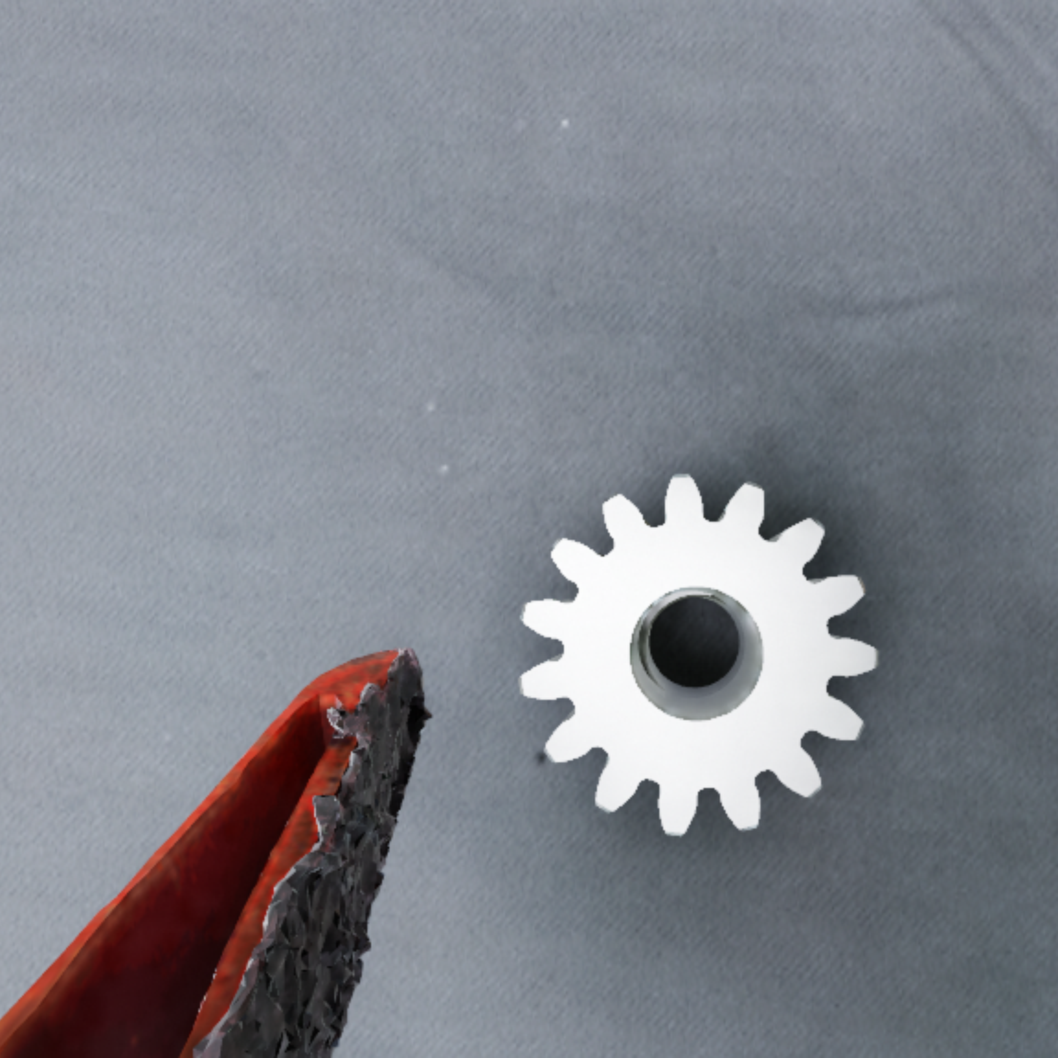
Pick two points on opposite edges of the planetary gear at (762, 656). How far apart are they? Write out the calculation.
Actual size ≈ 3.7 cm
Edges: (564, 651), (877, 660)
Size in pixels = √((877 − 564)² + (660 − 651)²) = 313 px
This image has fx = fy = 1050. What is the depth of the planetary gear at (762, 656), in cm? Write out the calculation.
Depth = focal length × actual size ÷ size in pixels = 1050 × 3.7 ÷ 313 = 12.4 cm
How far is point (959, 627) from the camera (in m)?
0.172
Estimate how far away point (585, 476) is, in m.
0.177
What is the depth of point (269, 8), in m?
0.184
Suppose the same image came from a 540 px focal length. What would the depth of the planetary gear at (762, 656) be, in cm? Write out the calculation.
Depth = focal length × actual size ÷ size in pixels = 540 × 3.7 ÷ 313 = 6.4 cm
